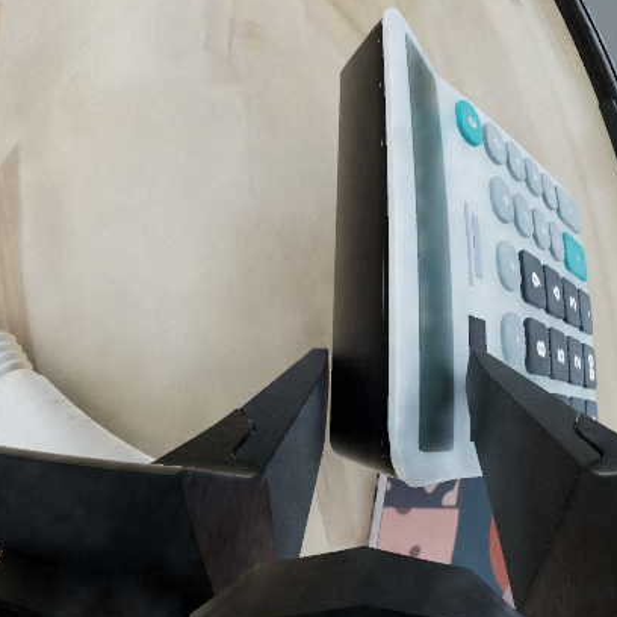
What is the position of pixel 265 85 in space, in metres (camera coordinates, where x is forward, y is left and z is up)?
(0.196, 0.020, 0.098)

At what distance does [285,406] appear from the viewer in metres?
0.077

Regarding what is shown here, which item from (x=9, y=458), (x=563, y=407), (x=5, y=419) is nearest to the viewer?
(x=9, y=458)

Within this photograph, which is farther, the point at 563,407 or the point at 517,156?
the point at 517,156

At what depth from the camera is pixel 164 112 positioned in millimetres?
177

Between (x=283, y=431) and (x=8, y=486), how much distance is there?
0.130 ft

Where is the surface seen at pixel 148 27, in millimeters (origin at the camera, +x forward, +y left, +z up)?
(179, 70, 124)

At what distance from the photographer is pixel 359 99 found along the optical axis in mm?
113

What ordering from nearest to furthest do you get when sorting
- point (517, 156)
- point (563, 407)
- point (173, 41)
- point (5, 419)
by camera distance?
point (563, 407)
point (5, 419)
point (517, 156)
point (173, 41)

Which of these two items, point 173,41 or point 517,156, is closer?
point 517,156

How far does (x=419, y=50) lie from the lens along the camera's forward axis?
0.120 meters

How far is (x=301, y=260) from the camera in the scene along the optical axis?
0.621ft

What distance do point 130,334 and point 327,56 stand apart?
15.6 cm

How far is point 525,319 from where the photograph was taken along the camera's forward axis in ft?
0.442

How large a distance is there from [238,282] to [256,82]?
91mm

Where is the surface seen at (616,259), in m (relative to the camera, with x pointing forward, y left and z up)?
(0.279, -0.207, 0.038)

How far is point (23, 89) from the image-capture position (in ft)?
0.511

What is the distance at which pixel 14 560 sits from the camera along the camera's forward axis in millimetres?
42

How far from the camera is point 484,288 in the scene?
124 mm

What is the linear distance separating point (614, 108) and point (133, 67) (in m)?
0.327

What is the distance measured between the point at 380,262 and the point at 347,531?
0.131 meters

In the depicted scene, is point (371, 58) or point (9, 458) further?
point (371, 58)
